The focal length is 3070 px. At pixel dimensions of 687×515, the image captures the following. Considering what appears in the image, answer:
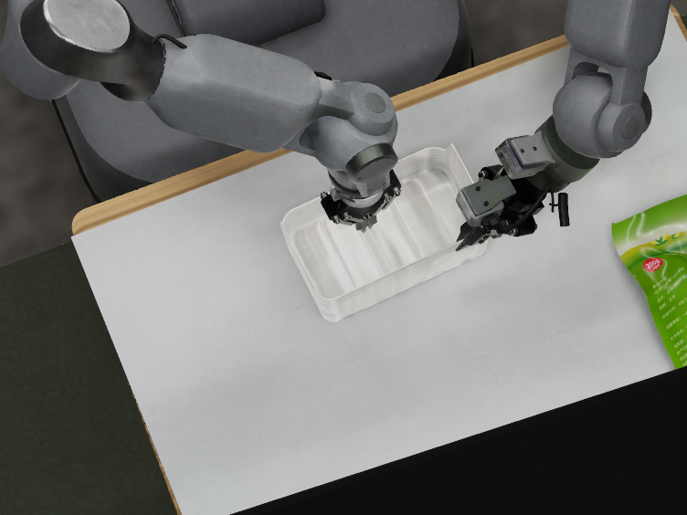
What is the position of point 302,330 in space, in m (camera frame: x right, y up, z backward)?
(-0.049, -0.087, -3.674)

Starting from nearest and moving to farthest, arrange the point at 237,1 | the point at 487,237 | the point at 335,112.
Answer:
the point at 335,112, the point at 487,237, the point at 237,1

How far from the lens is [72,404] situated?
14.237 ft

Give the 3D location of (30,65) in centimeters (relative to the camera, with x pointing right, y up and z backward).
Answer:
(-32.3, 19.8, -316.6)

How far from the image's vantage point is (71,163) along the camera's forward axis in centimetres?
447.7

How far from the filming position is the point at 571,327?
3660 mm

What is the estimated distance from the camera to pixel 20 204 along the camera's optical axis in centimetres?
445.7

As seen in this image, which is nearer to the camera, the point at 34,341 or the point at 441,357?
the point at 441,357

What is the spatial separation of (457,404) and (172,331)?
0.35 meters

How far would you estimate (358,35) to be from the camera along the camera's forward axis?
4227 mm

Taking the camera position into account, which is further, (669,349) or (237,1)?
(237,1)

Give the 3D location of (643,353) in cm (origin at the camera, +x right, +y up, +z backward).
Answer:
(35.5, -11.4, -364.3)

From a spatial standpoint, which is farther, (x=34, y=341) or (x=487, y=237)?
(x=34, y=341)

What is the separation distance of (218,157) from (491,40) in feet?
1.79

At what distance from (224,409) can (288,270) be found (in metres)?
0.19

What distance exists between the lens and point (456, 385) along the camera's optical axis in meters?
3.64

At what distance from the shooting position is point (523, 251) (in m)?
3.70

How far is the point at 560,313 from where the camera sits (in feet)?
12.03

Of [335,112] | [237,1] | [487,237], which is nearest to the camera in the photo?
[335,112]

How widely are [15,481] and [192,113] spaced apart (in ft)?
3.87

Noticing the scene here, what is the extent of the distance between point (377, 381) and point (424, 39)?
73.7 cm

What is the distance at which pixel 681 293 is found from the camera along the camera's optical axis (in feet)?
11.89

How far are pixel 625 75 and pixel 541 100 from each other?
1.379 feet
